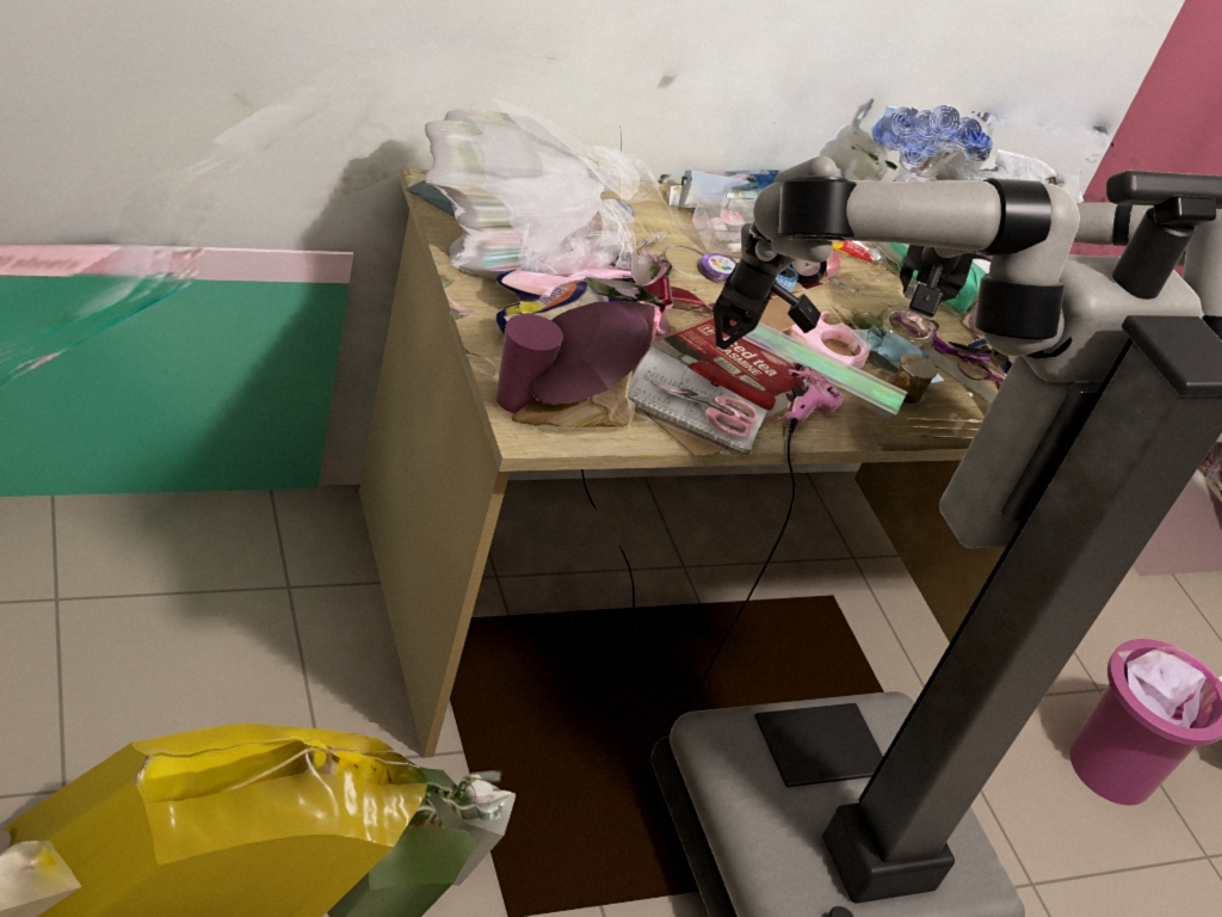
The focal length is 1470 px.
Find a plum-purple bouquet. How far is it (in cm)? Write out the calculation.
Pixel: (587, 357)
Edge pixels: (496, 388), (658, 299)
Span in pixels = sqrt((658 - 496)**2 + (388 - 299)**2) = 185 px
Physical span ~ 26.4 cm
Depth = focal length * physical span / span in pixels = 1470 * 26.4 / 185 = 209.8 cm
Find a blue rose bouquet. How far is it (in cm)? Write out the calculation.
Pixel: (918, 137)
Edge pixels: (879, 143), (992, 141)
Span in pixels = sqrt((992 - 879)**2 + (143 - 141)**2) = 113 px
Physical span ~ 19.1 cm
Depth = focal length * physical span / span in pixels = 1470 * 19.1 / 113 = 248.5 cm
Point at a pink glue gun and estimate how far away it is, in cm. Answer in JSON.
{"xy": [806, 400], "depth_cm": 220.9}
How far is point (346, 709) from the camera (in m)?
2.528
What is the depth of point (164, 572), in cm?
265.7
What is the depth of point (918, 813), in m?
2.131
